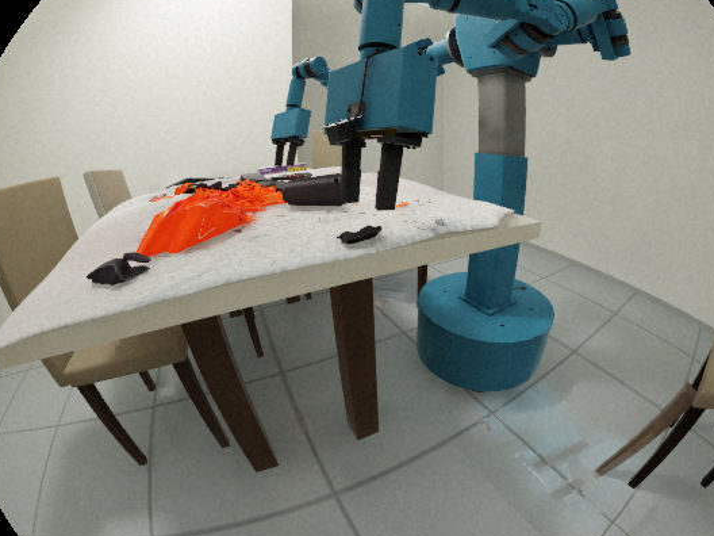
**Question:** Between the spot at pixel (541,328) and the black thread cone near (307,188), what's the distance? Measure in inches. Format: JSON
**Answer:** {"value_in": 35.2}

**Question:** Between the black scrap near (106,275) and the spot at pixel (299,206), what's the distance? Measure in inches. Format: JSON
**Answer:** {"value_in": 14.2}

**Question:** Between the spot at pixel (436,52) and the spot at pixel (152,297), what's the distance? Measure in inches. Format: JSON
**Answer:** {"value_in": 47.7}

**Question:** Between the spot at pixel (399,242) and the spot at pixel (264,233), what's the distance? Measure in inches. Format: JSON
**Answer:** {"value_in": 7.3}

